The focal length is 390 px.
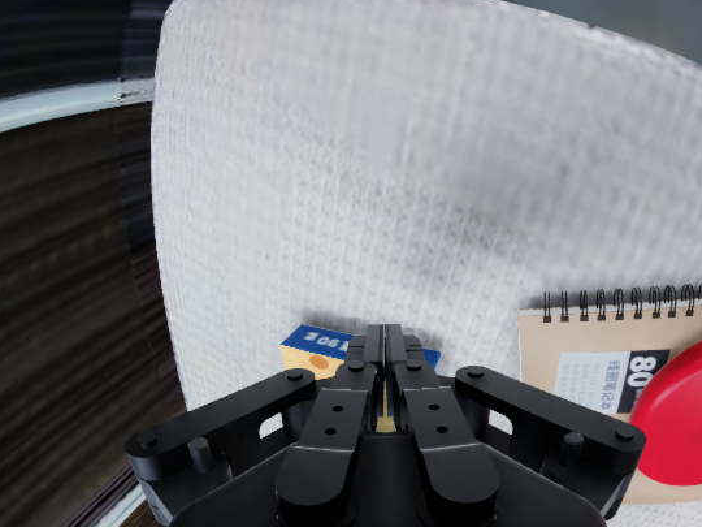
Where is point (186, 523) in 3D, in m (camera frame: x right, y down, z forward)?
(-0.031, 0.047, 0.055)

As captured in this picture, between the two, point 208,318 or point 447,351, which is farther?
point 208,318

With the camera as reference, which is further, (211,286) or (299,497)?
(211,286)

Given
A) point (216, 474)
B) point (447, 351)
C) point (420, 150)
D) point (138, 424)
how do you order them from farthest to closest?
1. point (138, 424)
2. point (447, 351)
3. point (420, 150)
4. point (216, 474)

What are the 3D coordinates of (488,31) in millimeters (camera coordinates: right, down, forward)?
(52, -91, 127)

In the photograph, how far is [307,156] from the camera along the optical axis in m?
0.186

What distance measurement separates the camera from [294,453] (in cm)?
6.6

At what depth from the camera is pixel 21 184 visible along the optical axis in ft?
1.035

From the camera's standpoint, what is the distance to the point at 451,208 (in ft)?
0.538

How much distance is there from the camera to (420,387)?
0.336ft

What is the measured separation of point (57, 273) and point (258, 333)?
0.311 m

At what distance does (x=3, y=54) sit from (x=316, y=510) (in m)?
0.373

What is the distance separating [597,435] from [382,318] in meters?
0.139

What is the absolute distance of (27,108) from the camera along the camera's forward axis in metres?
0.280

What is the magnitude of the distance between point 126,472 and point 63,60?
19.97 inches

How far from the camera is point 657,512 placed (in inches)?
6.62

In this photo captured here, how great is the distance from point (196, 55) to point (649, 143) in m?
0.230

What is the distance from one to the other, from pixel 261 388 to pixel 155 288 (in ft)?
1.585

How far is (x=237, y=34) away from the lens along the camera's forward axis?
0.175 m

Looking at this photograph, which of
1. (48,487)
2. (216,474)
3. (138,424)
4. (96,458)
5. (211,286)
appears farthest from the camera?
(138,424)

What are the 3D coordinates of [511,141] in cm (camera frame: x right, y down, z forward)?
(6.4, -4.9, 14.1)

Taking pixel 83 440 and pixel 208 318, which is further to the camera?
pixel 83 440

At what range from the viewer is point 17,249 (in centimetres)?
32.0
